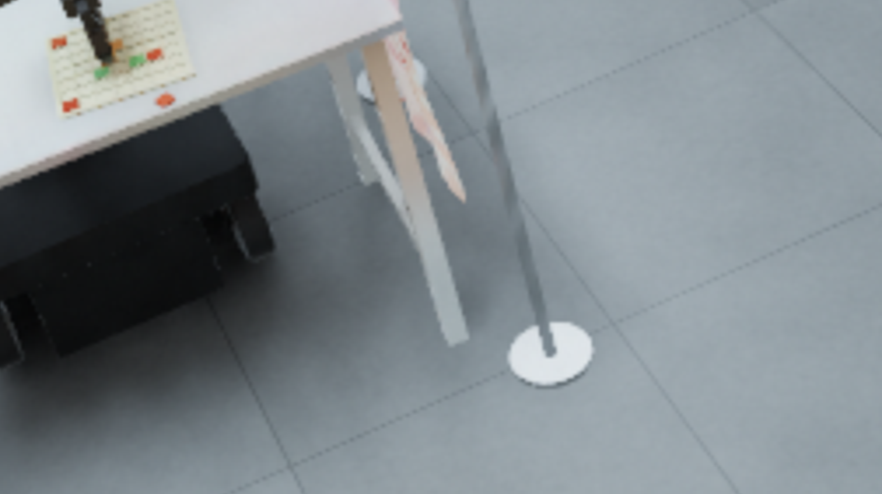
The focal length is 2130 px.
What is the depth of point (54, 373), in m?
3.93
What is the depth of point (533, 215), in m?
3.88
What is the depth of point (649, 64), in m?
4.10
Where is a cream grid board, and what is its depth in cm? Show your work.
Pixel: (124, 26)
Edge pixels: (53, 79), (185, 35)
Size in the image = sqrt((185 - 53)**2 + (79 - 35)**2) = 139 px
Physical size ~ 21.8 cm
Distance = focal length * physical size / size in the image = 2130 * 21.8 / 139 = 334.1 cm
